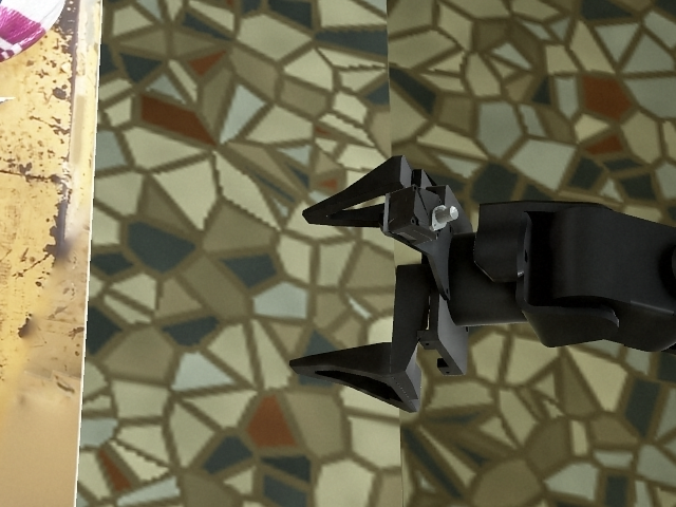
Pixel (351, 124) — depth (m)? Answer in a sentence.
Answer:
From the look of it, pixel (351, 124) is 2.34 m from the camera.
How much distance separates the camera from pixel (377, 8) (m)? Tell me briefly.
Answer:
Pixel (377, 8) appears at a camera distance of 2.45 m.
What's the distance from my viewpoint to pixel (668, 286) (m)? Tell me briefly.
Answer:
Pixel (668, 286) appears at a camera distance of 1.24 m.
Need depth of pixel (83, 399) from the camera. Report lengths in m. Answer in a sentence.
Answer:
Seen from the camera, pixel (83, 399) lies at a depth of 2.04 m.
Pixel (53, 294): less than 1.6 m from camera?
Answer:
Yep
